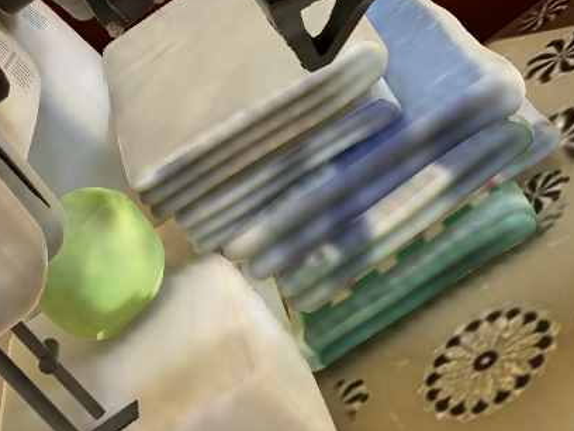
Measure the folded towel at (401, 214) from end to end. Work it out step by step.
Physical size ~ 15.1 cm
Opposite edges: (284, 297), (530, 124)
Apparent size = sqrt((530 - 284)**2 + (297 - 124)**2) = 301 px
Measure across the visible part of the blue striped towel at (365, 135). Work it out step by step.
Physical size ~ 17.6 cm
Opposite edges: (236, 265), (468, 33)
Apparent size = sqrt((468 - 236)**2 + (265 - 33)**2) = 328 px
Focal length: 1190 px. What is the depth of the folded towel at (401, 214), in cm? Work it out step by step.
Depth = focal length * physical size / apparent size = 1190 * 15.1 / 301 = 59.7 cm
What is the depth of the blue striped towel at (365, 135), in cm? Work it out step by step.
Depth = focal length * physical size / apparent size = 1190 * 17.6 / 328 = 63.9 cm
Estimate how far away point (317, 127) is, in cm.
60.2
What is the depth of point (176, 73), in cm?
66.3
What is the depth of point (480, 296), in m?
0.588
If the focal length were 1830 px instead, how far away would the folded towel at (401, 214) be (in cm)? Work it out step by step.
Depth = focal length * physical size / apparent size = 1830 * 15.1 / 301 = 91.8 cm
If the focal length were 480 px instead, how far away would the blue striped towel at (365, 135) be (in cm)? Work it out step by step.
Depth = focal length * physical size / apparent size = 480 * 17.6 / 328 = 25.8 cm
